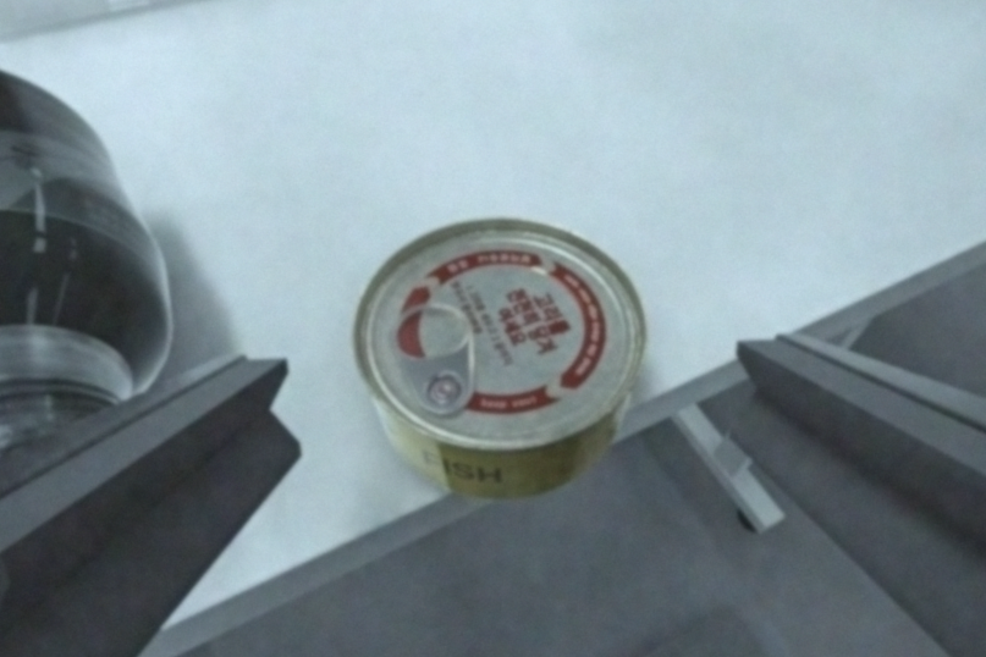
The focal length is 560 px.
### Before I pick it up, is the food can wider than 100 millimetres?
nope

